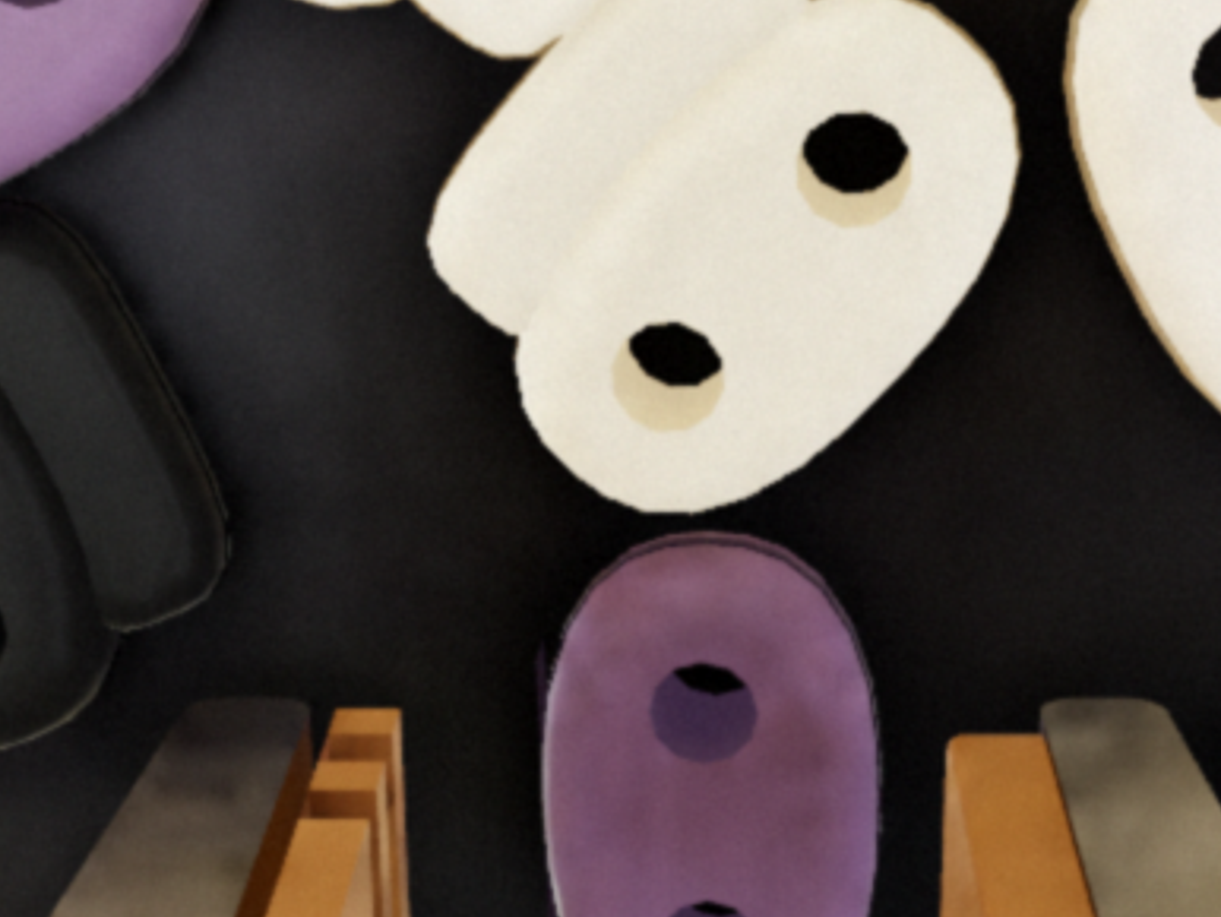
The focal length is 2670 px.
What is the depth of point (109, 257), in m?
0.09
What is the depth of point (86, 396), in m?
0.09
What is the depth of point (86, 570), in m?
0.09
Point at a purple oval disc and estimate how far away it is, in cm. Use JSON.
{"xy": [754, 782], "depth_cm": 9.4}
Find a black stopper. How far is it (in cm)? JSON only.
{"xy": [26, 479], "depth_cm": 9.1}
